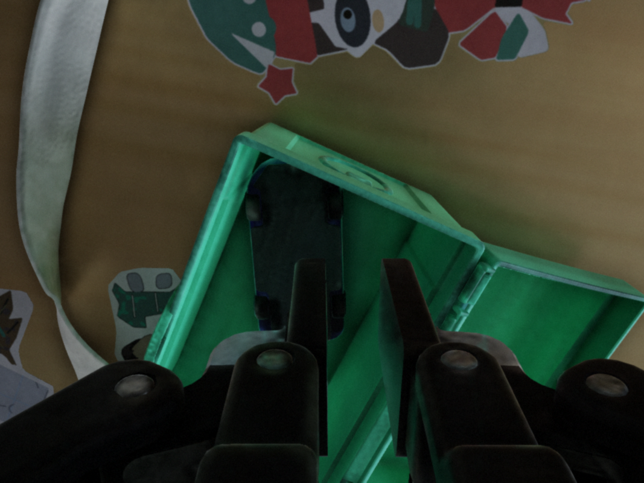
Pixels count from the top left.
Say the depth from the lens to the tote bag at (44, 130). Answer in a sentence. The camera is 0.200 m from the tote bag at (44, 130).
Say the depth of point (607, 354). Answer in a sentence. The camera is 0.208 m from point (607, 354).
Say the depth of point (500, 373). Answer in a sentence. The camera is 0.078 m from point (500, 373).
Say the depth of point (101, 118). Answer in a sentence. The camera is 0.213 m from point (101, 118).
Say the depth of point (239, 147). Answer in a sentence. The camera is 0.157 m from point (239, 147).
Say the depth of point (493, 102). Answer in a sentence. The camera is 0.205 m from point (493, 102).
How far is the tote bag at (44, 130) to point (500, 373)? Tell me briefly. roughly 0.179 m
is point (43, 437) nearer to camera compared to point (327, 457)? yes
